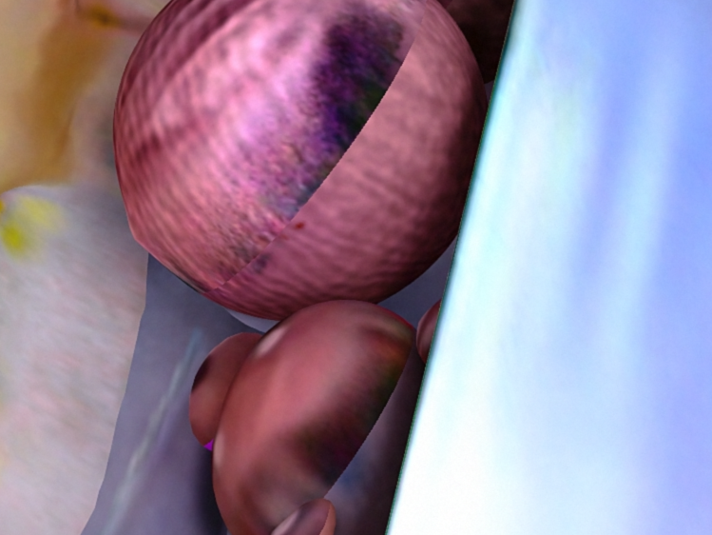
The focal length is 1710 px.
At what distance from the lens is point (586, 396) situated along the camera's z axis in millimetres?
295

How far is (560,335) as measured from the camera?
0.984ft

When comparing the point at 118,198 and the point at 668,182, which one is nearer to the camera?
the point at 668,182

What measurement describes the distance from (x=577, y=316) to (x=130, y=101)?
0.103 metres

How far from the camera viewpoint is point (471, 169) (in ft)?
1.152

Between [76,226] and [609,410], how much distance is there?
0.152 m

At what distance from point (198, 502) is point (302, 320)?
3.17 inches

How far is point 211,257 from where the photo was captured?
34.4cm

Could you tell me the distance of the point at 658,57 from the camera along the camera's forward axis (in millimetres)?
326

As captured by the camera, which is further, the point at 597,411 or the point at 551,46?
the point at 551,46

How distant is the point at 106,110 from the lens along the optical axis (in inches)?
16.17

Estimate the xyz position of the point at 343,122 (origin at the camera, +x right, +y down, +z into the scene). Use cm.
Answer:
(-0.2, -2.8, 32.8)

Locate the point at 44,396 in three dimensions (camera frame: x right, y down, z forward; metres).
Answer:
(-0.069, 0.029, 0.382)

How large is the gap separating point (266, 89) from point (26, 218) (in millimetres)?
89

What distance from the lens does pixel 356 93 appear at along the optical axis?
32.8cm

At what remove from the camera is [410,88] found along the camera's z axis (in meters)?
0.333

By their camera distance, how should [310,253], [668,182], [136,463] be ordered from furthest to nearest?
[136,463]
[310,253]
[668,182]

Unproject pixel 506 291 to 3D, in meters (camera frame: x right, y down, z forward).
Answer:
(0.027, 0.004, 0.303)

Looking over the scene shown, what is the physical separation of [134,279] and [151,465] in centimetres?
4.3

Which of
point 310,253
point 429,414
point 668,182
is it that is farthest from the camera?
point 310,253

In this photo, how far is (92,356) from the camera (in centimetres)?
39.1

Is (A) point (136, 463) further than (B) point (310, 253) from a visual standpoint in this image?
Yes

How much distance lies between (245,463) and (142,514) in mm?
80
